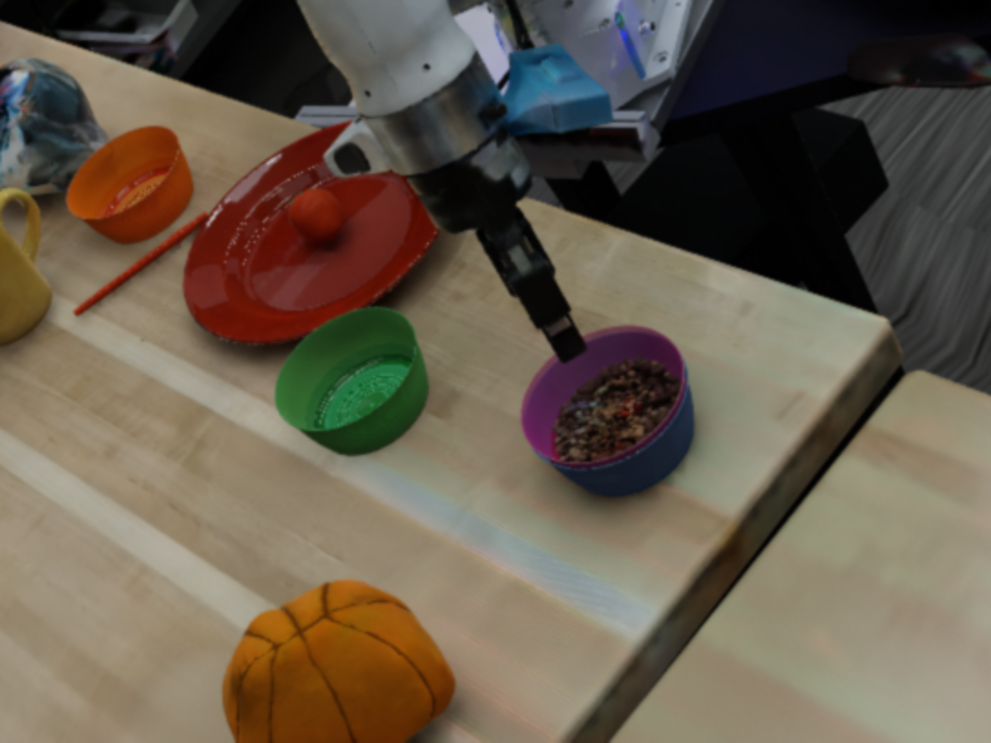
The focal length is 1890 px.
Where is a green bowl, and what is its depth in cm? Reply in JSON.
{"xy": [375, 380], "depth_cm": 146.7}
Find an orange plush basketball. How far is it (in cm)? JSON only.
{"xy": [325, 667], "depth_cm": 115.4}
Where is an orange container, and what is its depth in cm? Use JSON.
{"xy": [117, 176], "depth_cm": 179.6}
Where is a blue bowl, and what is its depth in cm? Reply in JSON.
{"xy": [623, 479], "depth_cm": 125.8}
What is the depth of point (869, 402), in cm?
129.5
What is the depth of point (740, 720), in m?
1.125
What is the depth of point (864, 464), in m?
1.217
